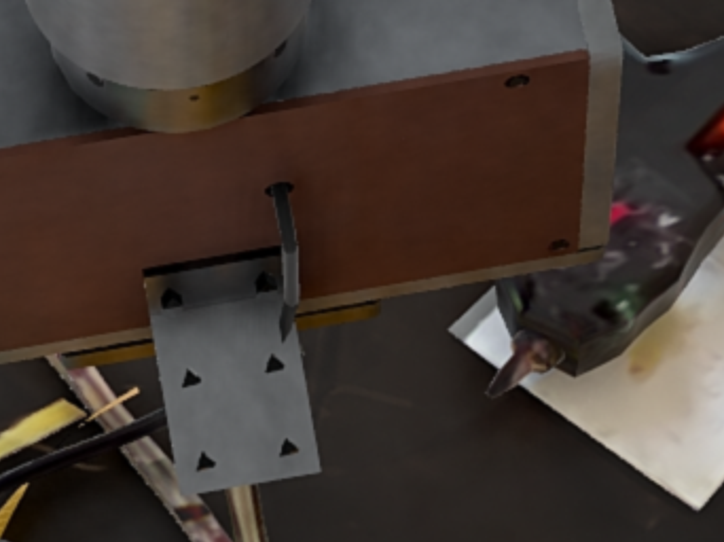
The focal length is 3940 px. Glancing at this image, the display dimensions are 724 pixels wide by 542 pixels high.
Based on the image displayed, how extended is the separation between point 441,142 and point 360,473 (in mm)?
239

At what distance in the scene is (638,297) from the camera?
0.933m

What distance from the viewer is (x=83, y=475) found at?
0.934 metres

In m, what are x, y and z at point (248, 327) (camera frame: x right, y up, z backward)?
(-0.021, -0.011, -0.747)

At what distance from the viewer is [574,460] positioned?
3.082 ft

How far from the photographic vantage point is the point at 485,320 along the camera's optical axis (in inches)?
37.64

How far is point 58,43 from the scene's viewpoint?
2.186ft

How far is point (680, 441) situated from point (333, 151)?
0.258m

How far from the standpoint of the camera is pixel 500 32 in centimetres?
69.3

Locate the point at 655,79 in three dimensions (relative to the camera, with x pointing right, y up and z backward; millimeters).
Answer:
(72, 47, -965)

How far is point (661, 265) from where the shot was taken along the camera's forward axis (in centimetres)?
93.7

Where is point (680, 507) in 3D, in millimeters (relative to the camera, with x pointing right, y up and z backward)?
(75, -56, -934)

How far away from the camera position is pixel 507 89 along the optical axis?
0.695 meters

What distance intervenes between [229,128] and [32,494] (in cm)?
26.0

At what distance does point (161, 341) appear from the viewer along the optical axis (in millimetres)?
746
